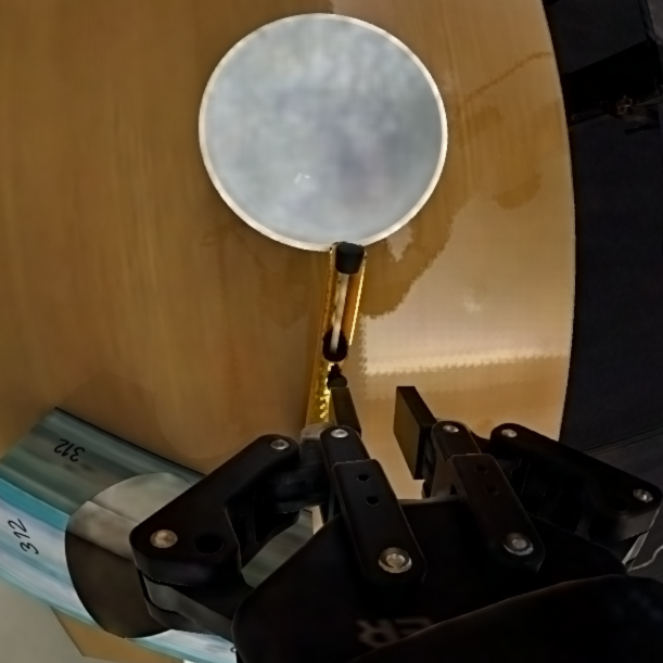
What's the distance to the spot at pixel (436,211) from the camera position? Answer: Depth: 27.7 cm.
What's the distance to the gold desoldering pump at (329,341) from the camera position? Answer: Depth: 24.8 cm.
What's the distance to the bowl at (347,98) from the camera position? Answer: Depth: 23.6 cm.
What's the distance to the striped cardboard box at (43,496) from the camera position? Answer: Depth: 20.3 cm.
What's the distance to the spot at pixel (117,157) from the camera position? Answer: Depth: 24.5 cm.
What's the distance to the spot at pixel (393,551) from the camera position? Answer: Depth: 7.1 cm.
How far does the spot at pixel (360,533) lie from the point of view of this shot? Answer: Its depth is about 7.7 cm.
